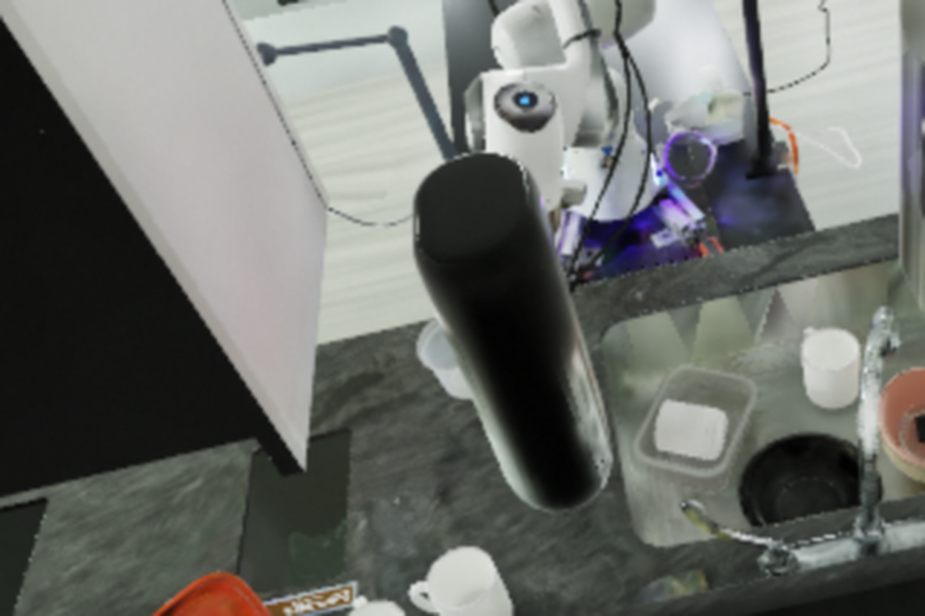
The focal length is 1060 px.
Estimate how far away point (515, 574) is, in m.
1.25
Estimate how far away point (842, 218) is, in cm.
282.4
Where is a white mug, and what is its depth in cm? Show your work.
Pixel: (831, 388)
Opposite edges: (829, 327), (829, 407)
Size in pixels = 407 - 327 = 80 px
Real size ~ 11.3 cm
Depth = focal length * real size / size in pixels = 1060 * 11.3 / 80 = 149.7 cm
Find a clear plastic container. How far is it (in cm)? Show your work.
Pixel: (689, 386)
Opposite edges: (672, 482), (717, 370)
Size in pixels = sqrt((717 - 672)**2 + (482 - 370)**2) = 121 px
Real size ~ 17.7 cm
Depth = focal length * real size / size in pixels = 1060 * 17.7 / 121 = 155.1 cm
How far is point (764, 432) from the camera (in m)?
1.50
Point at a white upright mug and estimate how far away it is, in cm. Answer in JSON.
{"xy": [466, 568], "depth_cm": 120.4}
